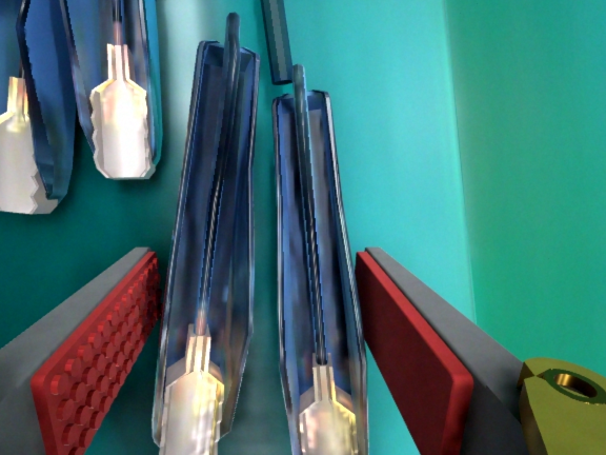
Which sits in front relative to the camera, the dark blue cable connector at pixel 104,71 or the surface at 74,2? Answer: surface at 74,2
Which sits in front relative to the camera, the surface at 411,429 or the surface at 104,145? Answer: surface at 411,429
Which sits in front relative to the camera, the surface at 332,256 or the surface at 358,310? Answer: surface at 358,310
Which sits in front relative to the camera, the surface at 56,367 or the surface at 18,191? Answer: surface at 56,367
Distance from the dark blue cable connector at pixel 104,71 to the surface at 74,2? Give it in millimeters. Number only. Answer: 24
